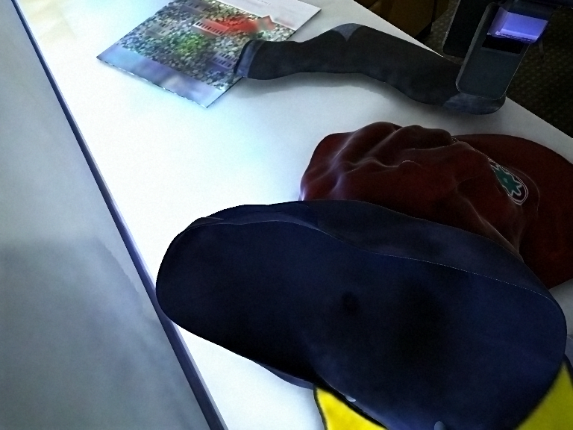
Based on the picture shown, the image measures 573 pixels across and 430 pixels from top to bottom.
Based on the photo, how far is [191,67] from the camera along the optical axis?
0.519 metres

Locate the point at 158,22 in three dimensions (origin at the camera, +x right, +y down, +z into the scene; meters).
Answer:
(-0.189, -0.285, 0.585)

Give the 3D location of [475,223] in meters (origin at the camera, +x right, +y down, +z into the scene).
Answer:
(0.117, 0.005, 0.245)

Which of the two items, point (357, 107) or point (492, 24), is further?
point (357, 107)

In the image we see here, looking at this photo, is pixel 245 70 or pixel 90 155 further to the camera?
pixel 245 70

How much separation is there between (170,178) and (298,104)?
0.552 ft

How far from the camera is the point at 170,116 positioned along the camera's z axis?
0.481 meters

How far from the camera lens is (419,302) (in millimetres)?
241

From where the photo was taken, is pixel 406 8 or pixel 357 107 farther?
pixel 406 8

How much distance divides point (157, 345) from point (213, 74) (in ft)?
1.191

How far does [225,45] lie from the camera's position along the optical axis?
531mm

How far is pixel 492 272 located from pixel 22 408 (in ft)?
0.605

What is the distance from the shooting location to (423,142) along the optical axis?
0.287m

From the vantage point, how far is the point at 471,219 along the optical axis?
0.802 feet

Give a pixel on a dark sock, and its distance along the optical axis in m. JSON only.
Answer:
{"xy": [389, 60], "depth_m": 0.448}

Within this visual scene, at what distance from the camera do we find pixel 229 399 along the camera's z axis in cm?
30.7

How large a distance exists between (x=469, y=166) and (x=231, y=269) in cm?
17.3

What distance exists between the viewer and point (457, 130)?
0.406 meters
